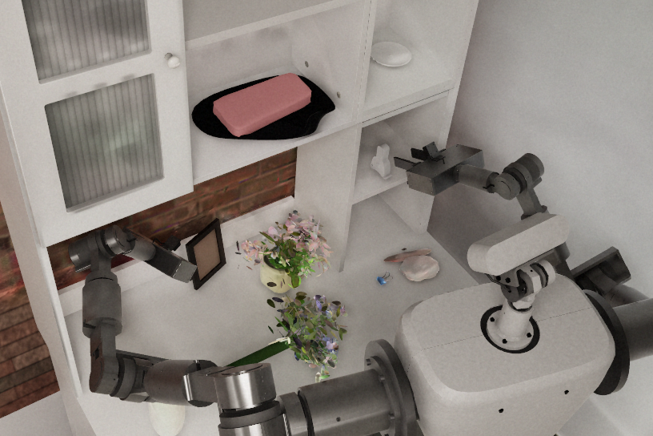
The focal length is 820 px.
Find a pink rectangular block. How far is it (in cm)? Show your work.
Location: (257, 102)
Opposite edges: (220, 120), (309, 88)
Span in pixels = √((309 − 220)² + (120 − 88)²) = 95 px
Physical span ≈ 21.2 cm
Depth = focal length × physical span / span in pixels = 820 × 21.2 / 95 = 183.0 cm
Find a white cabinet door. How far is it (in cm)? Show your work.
Location: (128, 114)
Opposite edges: (4, 111), (186, 65)
Span in pixels = √((186 − 4)² + (111 − 65)²) = 188 px
Physical span ≈ 29.7 cm
Depth = focal length × physical span / span in pixels = 820 × 29.7 / 188 = 129.5 cm
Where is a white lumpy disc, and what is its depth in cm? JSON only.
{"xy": [419, 265], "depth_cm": 220.0}
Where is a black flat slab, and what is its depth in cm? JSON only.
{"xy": [317, 110], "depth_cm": 179.9}
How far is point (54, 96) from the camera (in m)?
1.28
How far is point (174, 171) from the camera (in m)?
1.54
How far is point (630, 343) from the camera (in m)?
1.35
